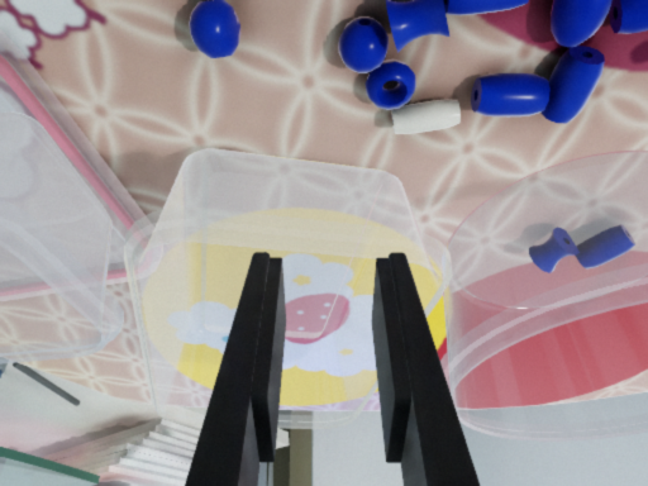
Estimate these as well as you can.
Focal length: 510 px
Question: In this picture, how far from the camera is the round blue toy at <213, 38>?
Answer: 147 mm

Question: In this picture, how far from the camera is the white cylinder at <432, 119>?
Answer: 180 mm

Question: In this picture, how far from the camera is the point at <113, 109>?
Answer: 185 mm

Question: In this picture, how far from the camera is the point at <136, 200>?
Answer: 223 mm

